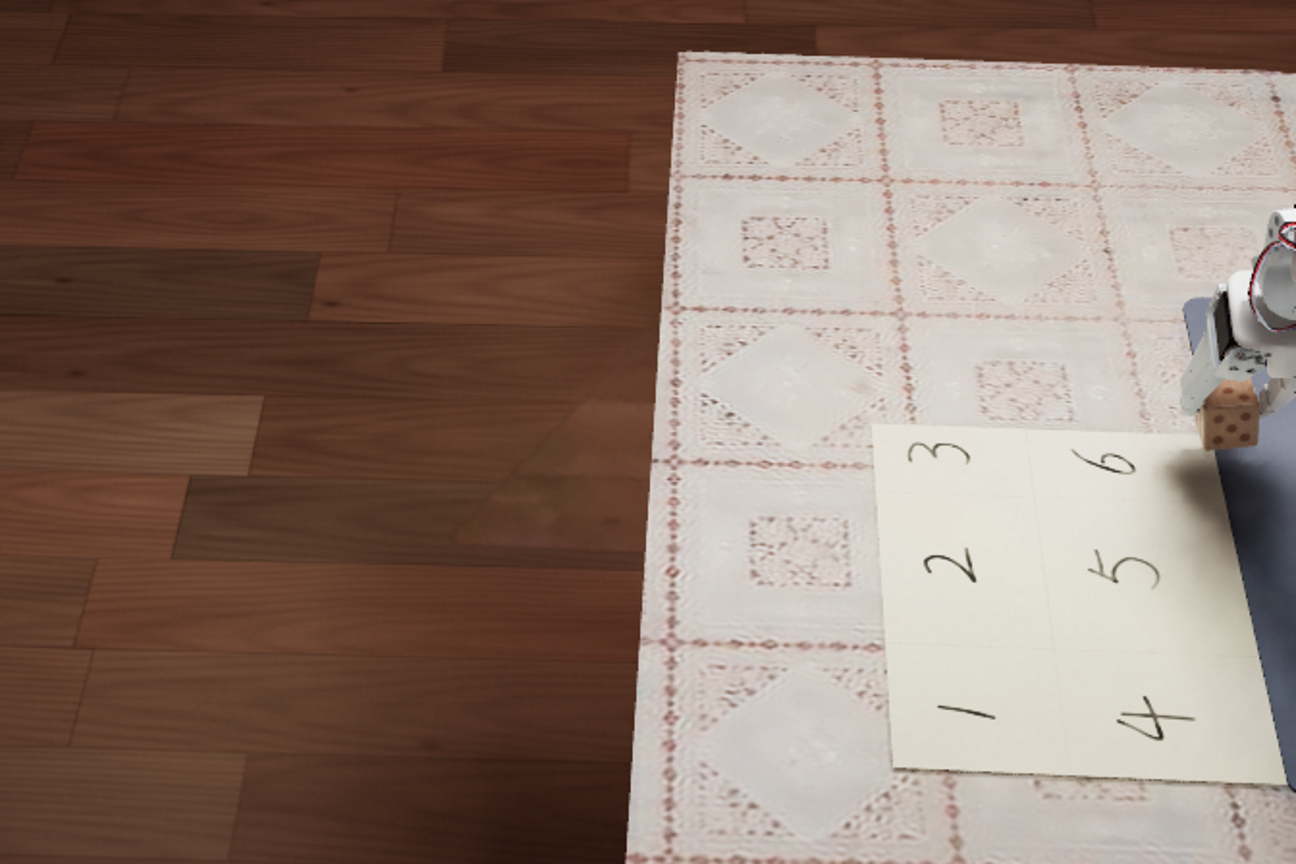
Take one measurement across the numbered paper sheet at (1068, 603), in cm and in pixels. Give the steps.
Real span ~ 19.0 cm
Edge pixels: (881, 597), (1249, 610)
Span in the image = sqrt((1249 - 881)**2 + (610 - 597)**2) = 368 px
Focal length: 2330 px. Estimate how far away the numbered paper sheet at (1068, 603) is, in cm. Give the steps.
Depth = focal length * real span / span in the image = 2330 * 19.0 / 368 = 120.3 cm
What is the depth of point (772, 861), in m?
1.088
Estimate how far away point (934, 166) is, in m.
1.517
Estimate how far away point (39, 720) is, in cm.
217.2
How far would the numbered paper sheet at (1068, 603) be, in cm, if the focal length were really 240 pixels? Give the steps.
Depth = focal length * real span / span in the image = 240 * 19.0 / 368 = 12.4 cm
